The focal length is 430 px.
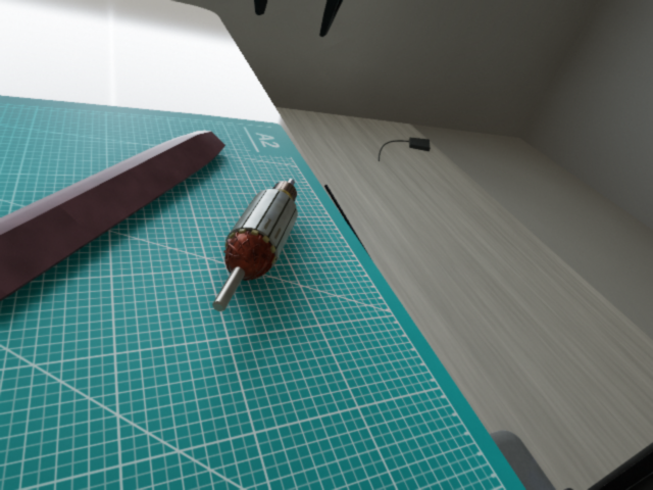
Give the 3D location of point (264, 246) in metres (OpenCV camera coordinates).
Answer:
(-0.034, 0.001, 0.235)

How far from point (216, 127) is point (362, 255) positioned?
19.9cm

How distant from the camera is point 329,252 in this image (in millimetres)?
290

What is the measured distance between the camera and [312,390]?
20.1 centimetres

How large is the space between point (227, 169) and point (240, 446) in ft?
0.734

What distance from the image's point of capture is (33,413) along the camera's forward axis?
16.0 cm

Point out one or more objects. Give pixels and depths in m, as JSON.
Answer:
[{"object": "silver armature", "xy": [266, 228], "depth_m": 0.241}, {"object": "long maroon bar", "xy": [31, 253], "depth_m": 0.205}]

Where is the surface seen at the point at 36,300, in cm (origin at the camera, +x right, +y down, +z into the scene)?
(-13.5, 2.6, 19.9)

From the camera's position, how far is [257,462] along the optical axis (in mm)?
168

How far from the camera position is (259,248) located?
0.231 meters

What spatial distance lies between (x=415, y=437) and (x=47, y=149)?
29.8cm

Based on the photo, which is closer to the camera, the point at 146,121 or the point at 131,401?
the point at 131,401

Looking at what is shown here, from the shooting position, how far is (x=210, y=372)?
0.194 m

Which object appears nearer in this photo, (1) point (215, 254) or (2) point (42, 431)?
(2) point (42, 431)

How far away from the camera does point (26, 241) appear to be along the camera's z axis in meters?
0.206

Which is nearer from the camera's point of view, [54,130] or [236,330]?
[236,330]

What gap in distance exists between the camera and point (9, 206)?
243 mm

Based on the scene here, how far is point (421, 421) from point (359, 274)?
103 millimetres
